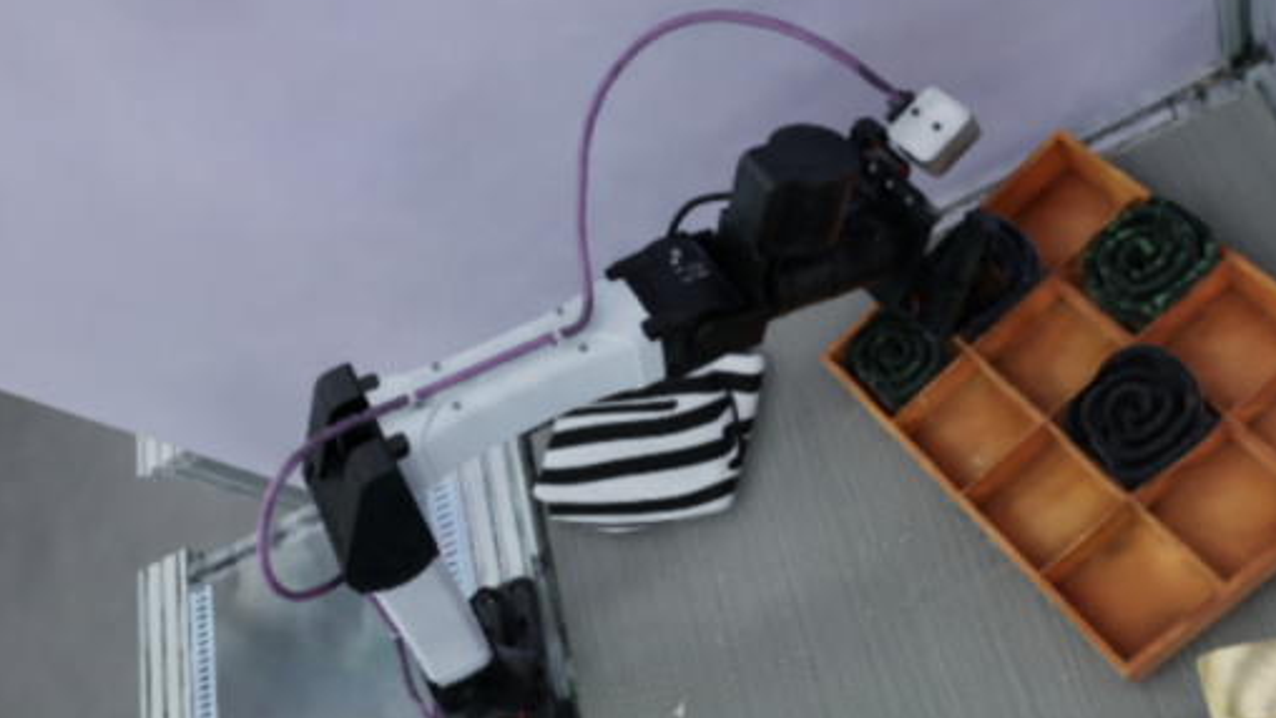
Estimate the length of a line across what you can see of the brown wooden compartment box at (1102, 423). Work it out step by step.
Physical size ≈ 26.6 cm
Edge pixels: (987, 534), (1263, 271)
Size in pixels = √((1263 − 987)² + (534 − 271)²) = 381 px
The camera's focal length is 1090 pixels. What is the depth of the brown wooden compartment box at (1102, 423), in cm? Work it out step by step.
Distance = focal length × physical size ÷ size in pixels = 1090 × 26.6 ÷ 381 = 76.1 cm
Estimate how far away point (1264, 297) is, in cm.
77.6
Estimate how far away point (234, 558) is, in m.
1.341
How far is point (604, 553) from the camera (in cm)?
104.2
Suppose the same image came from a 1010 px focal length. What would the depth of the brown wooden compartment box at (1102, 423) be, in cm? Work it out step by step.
Distance = focal length × physical size ÷ size in pixels = 1010 × 26.6 ÷ 381 = 70.5 cm
